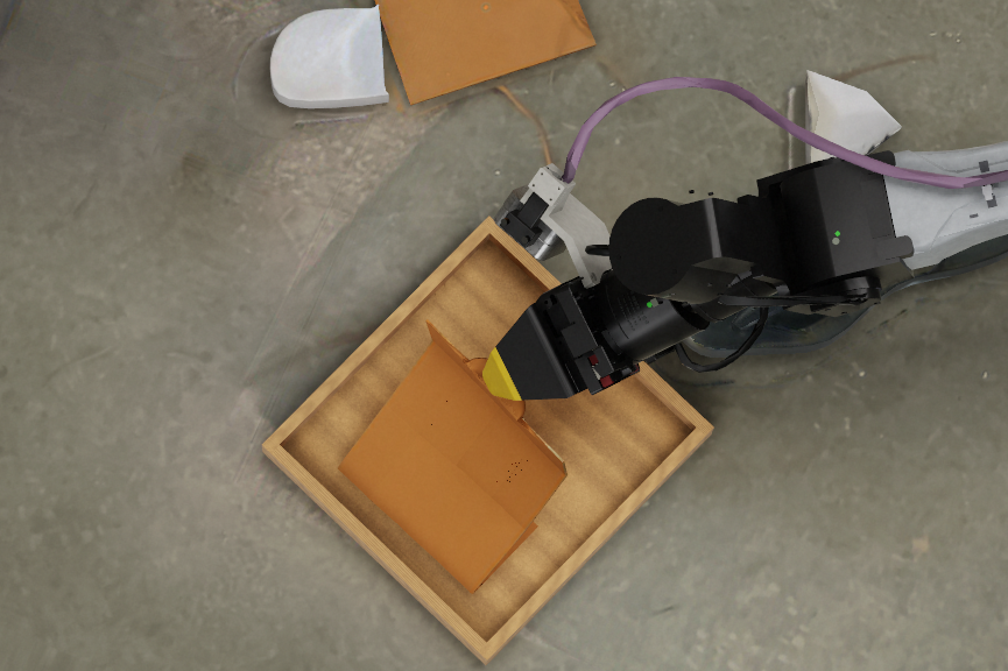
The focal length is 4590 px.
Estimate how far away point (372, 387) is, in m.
2.962
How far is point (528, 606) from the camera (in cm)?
292.0
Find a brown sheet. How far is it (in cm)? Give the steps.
Pixel: (428, 436)
Edges: (391, 395), (535, 528)
Apparent size = sqrt((535 - 391)^2 + (528 - 395)^2) = 196 px
Real size ≈ 13.0 cm
Depth = focal length * real size / apparent size = 4590 * 13.0 / 196 = 304.4 cm
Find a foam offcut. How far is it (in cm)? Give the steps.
Pixel: (346, 68)
Edges: (270, 64), (382, 54)
Apparent size = sqrt((382 - 270)^2 + (64 - 54)^2) = 112 px
Real size ≈ 7.3 cm
Depth = focal length * real size / apparent size = 4590 * 7.3 / 112 = 299.2 cm
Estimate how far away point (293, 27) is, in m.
2.992
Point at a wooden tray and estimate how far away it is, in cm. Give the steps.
Pixel: (523, 617)
Edges: (483, 657), (701, 432)
Apparent size = sqrt((701 - 483)^2 + (657 - 432)^2) = 313 px
Real size ≈ 20.2 cm
Depth = focal length * real size / apparent size = 4590 * 20.2 / 313 = 296.2 cm
